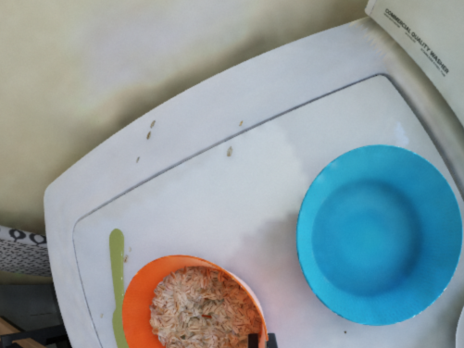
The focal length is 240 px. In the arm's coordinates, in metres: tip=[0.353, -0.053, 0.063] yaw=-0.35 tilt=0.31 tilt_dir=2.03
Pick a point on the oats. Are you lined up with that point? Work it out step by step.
Oats: pixel (238, 342)
Going straight down, the gripper lands at: (263, 339)
Offset right in the picture ≈ -0.025 m
Offset up in the picture ≈ -0.014 m
Picture right, in the arm's axes = (cos(yaw), sin(yaw)) = (cos(-0.35), sin(-0.35)) = (0.939, -0.343)
Picture up, in the arm's axes = (-sin(yaw), cos(yaw)) = (0.343, 0.939)
Move = offset right · picture right + offset up · picture up = -0.025 · (0.939, -0.343) + (-0.014) · (0.343, 0.939) = (-0.028, -0.005) m
New position = tip + move = (0.353, -0.053) + (-0.028, -0.005) = (0.325, -0.058) m
Distance to move = √((-0.028)² + (-0.005)²) = 0.028 m
Lined up (within 0.02 m)? 0.028 ≥ 0.02, so no
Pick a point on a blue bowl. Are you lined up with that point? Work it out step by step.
Blue bowl: pixel (351, 232)
Going straight down, the gripper lands at: (263, 339)
Offset right in the picture ≈ 0.067 m
Offset up in the picture ≈ 0.078 m
Picture right, in the arm's axes = (cos(yaw), sin(yaw)) = (cos(-0.35), sin(-0.35)) = (0.939, -0.343)
Picture up, in the arm's axes = (-sin(yaw), cos(yaw)) = (0.343, 0.939)
Move = offset right · picture right + offset up · picture up = 0.067 · (0.939, -0.343) + 0.078 · (0.343, 0.939) = (0.090, 0.050) m
New position = tip + move = (0.353, -0.053) + (0.090, 0.050) = (0.443, -0.003) m
Distance to move = √(0.090² + 0.050²) = 0.103 m
Lined up (within 0.02 m)? 0.103 ≥ 0.02, so no
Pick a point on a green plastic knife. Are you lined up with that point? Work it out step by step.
Green plastic knife: pixel (118, 256)
Going straight down, the gripper lands at: (263, 339)
Offset right in the picture ≈ -0.158 m
Offset up in the picture ≈ 0.051 m
Picture right, in the arm's axes = (cos(yaw), sin(yaw)) = (cos(-0.35), sin(-0.35)) = (0.939, -0.343)
Picture up, in the arm's axes = (-sin(yaw), cos(yaw)) = (0.343, 0.939)
Move = offset right · picture right + offset up · picture up = -0.158 · (0.939, -0.343) + 0.051 · (0.343, 0.939) = (-0.131, 0.102) m
New position = tip + move = (0.353, -0.053) + (-0.131, 0.102) = (0.222, 0.049) m
Distance to move = √((-0.131)² + 0.102²) = 0.166 m
Lined up (within 0.02 m)? 0.166 ≥ 0.02, so no
